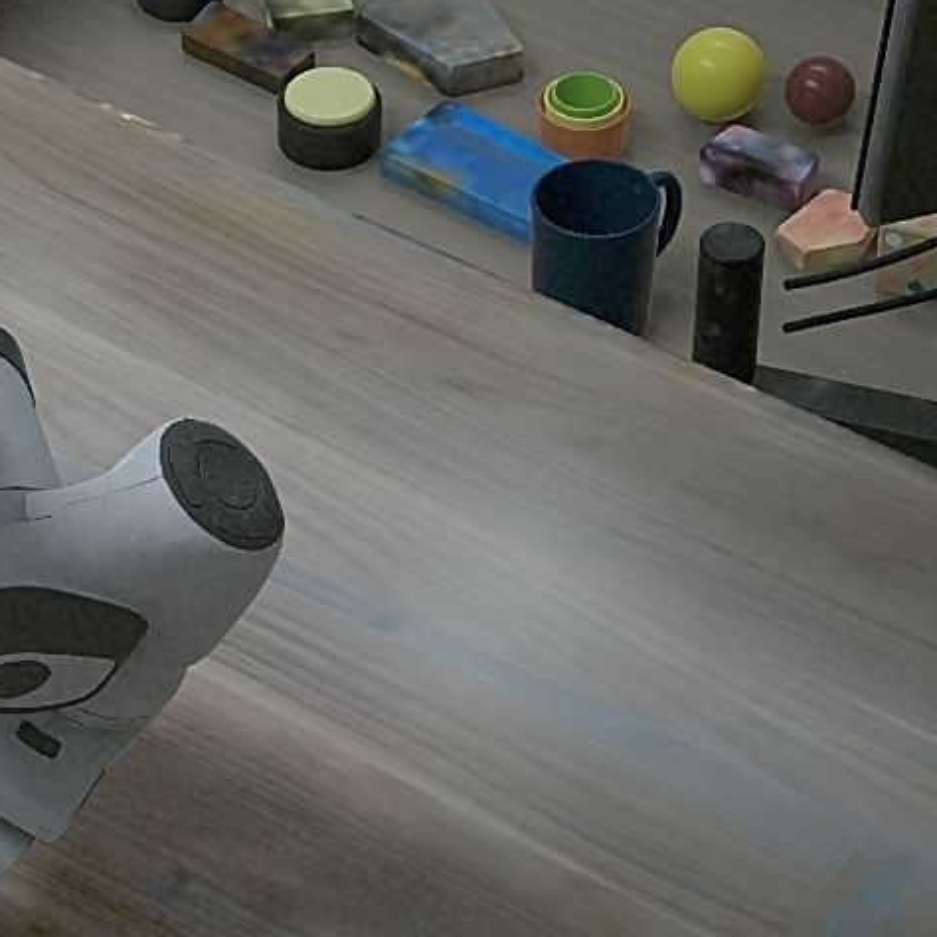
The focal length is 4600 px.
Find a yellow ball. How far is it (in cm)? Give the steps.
Position in the image: (712, 74)
Opposite edges: (686, 107), (752, 41)
Size in pixels = √((752 - 686)² + (107 - 41)²) = 93 px
Physical size ≈ 5.7 cm
Depth = focal length × physical size / size in pixels = 4600 × 5.7 / 93 = 281.9 cm
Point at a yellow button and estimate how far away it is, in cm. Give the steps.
Position in the image: (313, 115)
Opposite edges: (276, 119), (383, 119)
Size in pixels = 383 - 276 = 107 px
Physical size ≈ 6.6 cm
Depth = focal length × physical size / size in pixels = 4600 × 6.6 / 107 = 283.7 cm
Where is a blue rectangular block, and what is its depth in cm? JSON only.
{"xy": [489, 184], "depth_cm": 281.8}
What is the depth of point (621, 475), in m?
2.403
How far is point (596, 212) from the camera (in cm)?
273.8
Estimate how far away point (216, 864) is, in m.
2.215
